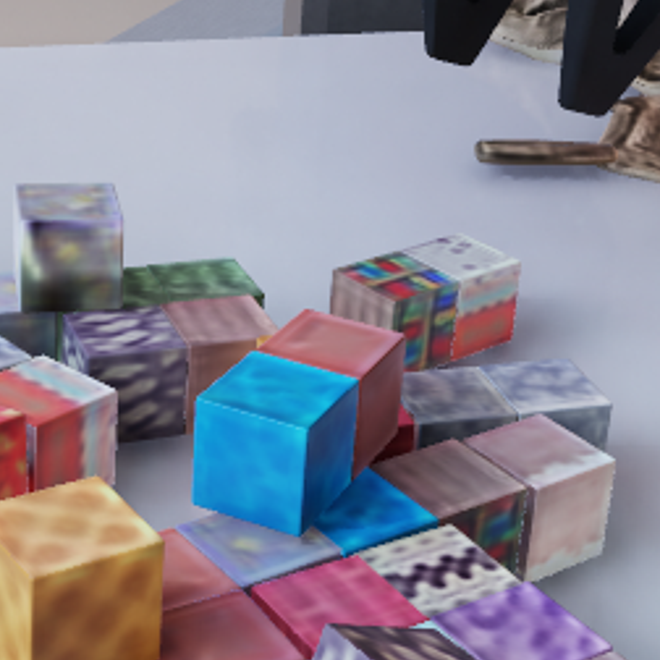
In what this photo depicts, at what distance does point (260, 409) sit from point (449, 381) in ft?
0.221

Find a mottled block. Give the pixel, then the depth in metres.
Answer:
[66, 218], 0.343 metres

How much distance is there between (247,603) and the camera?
266mm

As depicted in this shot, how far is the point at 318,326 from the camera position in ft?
1.010

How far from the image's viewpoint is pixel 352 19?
0.714 meters

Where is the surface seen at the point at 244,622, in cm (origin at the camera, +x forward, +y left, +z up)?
(26.2, 1.2, -4.3)

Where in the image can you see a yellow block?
(72, 574)

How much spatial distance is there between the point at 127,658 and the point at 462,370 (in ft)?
0.375

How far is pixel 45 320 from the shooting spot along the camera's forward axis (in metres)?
0.353

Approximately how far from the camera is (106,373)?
33.8cm

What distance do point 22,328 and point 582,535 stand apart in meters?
0.119

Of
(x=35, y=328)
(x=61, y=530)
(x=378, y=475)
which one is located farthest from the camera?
(x=35, y=328)

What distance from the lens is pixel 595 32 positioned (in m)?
0.367

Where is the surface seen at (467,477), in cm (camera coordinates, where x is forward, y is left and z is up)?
(30.5, -2.4, -2.6)

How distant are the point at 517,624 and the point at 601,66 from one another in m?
0.151

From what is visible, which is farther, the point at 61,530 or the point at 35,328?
the point at 35,328

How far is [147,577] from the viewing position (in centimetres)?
24.4

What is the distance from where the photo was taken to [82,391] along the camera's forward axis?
12.69 inches
